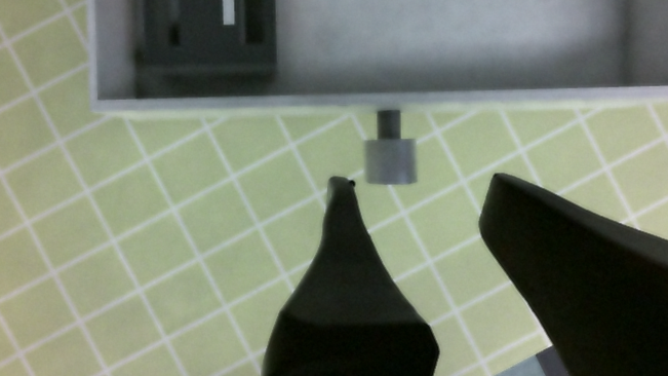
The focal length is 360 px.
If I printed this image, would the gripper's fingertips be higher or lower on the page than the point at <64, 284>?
higher
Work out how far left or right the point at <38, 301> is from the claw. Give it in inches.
left 8.5 inches
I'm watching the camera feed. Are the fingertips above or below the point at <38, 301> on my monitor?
above
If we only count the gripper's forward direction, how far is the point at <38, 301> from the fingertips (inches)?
3.1 inches
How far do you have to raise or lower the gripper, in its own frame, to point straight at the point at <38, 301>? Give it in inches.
down 5.5 inches
